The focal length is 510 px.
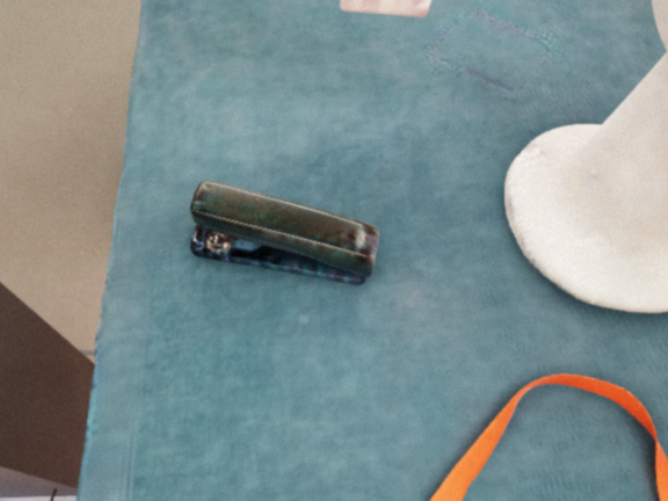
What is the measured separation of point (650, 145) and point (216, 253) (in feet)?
0.84

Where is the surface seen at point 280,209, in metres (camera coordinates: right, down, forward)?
(-0.033, -0.025, 0.313)

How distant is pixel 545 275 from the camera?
344 mm

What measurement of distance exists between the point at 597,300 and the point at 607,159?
87mm

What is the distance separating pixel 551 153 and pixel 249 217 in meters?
0.22

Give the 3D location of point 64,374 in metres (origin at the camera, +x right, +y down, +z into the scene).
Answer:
(-0.295, 0.135, 0.543)

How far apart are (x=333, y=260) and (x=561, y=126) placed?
216mm

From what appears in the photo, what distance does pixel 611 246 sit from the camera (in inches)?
13.01

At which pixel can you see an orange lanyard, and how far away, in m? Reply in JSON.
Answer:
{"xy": [451, 492], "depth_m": 0.274}

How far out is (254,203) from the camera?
31.1 cm

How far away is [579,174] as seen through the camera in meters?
0.34

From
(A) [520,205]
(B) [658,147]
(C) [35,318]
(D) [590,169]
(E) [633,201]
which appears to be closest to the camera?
(B) [658,147]

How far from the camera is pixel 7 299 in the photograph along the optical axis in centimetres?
44.2

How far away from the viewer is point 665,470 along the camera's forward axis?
28.3 centimetres

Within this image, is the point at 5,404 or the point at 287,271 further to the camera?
the point at 5,404

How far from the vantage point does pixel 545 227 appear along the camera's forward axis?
1.130 ft

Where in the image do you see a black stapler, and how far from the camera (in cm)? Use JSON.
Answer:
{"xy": [348, 260], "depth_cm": 31.5}

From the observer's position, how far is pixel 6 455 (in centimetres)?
43.3

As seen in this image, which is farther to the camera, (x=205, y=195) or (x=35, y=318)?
(x=35, y=318)
